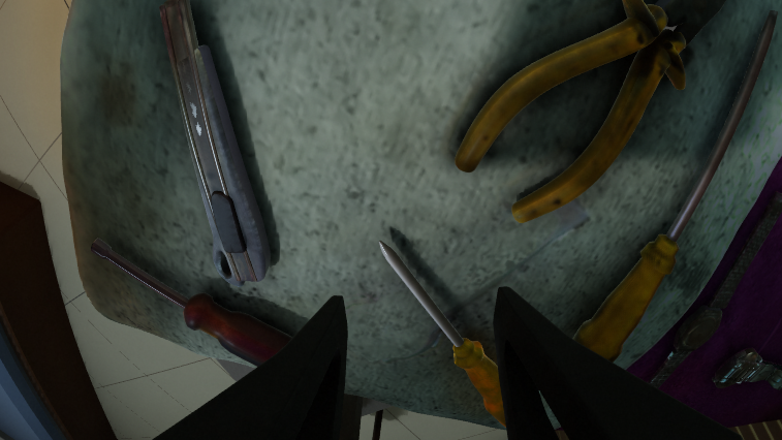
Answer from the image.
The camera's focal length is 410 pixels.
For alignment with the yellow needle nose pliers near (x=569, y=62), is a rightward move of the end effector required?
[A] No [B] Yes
B

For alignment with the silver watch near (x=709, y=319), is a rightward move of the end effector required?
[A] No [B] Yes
B

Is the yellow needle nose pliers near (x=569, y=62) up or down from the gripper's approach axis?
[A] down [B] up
B

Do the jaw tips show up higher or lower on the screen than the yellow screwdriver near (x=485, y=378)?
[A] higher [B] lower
A

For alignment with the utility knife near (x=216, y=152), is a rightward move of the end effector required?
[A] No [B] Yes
A

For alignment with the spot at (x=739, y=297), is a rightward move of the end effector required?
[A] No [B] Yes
B

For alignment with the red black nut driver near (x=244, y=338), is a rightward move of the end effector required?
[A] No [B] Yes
A

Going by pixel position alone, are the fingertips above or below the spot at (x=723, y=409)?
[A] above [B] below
A

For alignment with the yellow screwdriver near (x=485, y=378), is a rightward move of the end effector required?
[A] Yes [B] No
A

